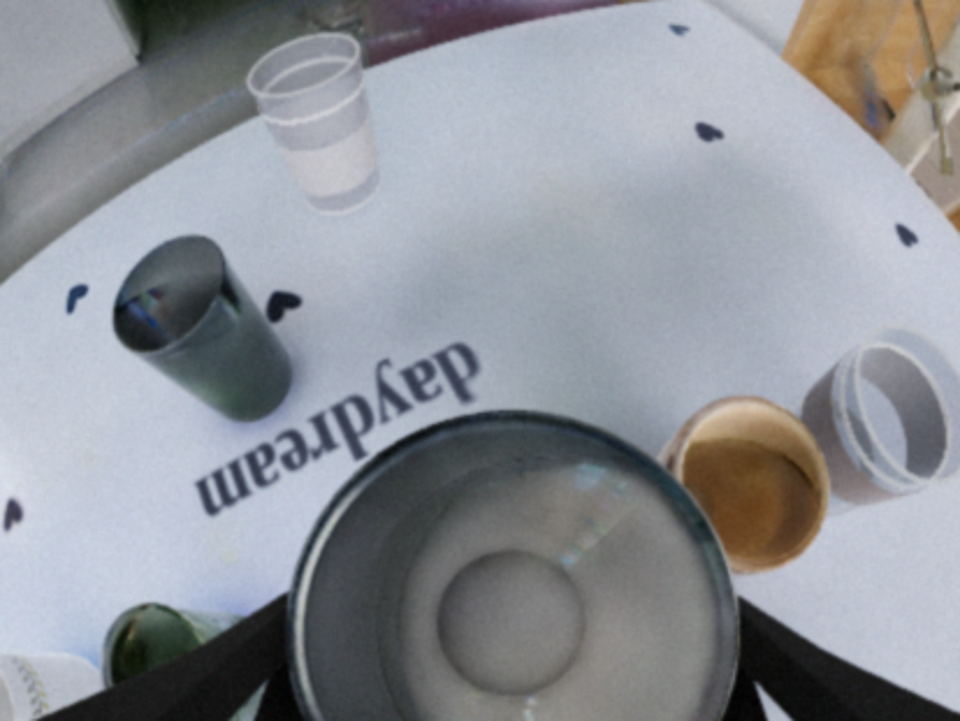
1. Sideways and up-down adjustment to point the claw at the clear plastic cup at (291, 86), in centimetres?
15.6 to the left, 16.7 up
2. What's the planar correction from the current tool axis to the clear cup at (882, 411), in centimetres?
21.8 to the right, 2.4 down
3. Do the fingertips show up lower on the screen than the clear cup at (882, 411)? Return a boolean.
True
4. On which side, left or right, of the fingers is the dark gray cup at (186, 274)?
left
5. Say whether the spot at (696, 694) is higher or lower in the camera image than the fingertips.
Lower
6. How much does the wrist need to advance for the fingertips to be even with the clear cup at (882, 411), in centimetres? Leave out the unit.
16.4
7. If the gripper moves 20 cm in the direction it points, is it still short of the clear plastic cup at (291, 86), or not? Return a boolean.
True
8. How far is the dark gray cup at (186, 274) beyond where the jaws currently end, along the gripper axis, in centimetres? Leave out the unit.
18.9
